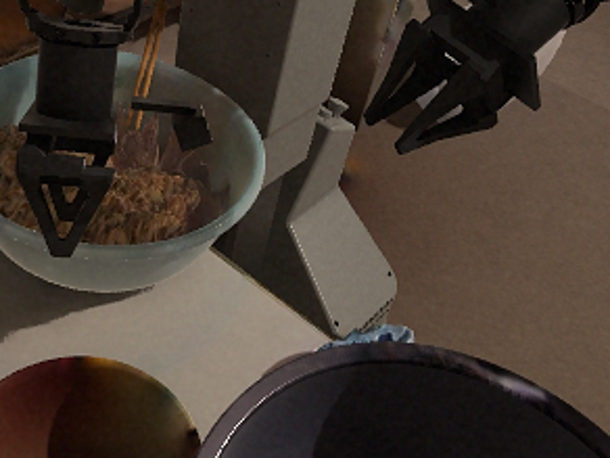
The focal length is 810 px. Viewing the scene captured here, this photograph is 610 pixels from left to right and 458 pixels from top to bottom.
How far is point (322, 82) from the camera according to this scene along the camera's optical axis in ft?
3.793

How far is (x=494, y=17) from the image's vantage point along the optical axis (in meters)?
0.579

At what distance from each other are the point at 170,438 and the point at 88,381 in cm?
8.8

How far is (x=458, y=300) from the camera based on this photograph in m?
2.138

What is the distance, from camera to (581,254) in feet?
7.770

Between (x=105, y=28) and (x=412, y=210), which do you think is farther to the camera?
(x=412, y=210)

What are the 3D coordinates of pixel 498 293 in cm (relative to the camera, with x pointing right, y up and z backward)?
(49.6, -16.4, -218.5)

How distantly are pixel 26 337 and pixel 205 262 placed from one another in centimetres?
22.3

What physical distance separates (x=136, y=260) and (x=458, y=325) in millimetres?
1408

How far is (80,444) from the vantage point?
0.740 m

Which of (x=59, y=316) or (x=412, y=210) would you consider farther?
(x=412, y=210)

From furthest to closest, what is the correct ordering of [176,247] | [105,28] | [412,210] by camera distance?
[412,210]
[176,247]
[105,28]

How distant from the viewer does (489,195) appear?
247.3cm

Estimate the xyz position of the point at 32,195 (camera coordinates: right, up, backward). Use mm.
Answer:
(-190, 23, -547)

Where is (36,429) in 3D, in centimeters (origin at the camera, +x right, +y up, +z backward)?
(-24.2, -18.0, -72.0)

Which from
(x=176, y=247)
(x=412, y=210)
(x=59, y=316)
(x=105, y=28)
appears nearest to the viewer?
(x=105, y=28)

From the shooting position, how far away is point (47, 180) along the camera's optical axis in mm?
548

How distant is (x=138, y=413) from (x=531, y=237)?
1.831 metres

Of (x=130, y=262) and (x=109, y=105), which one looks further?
(x=130, y=262)

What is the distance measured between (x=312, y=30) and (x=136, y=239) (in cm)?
37.6

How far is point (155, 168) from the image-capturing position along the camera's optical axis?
0.954 metres

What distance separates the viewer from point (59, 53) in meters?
0.542

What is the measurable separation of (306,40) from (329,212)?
574 millimetres
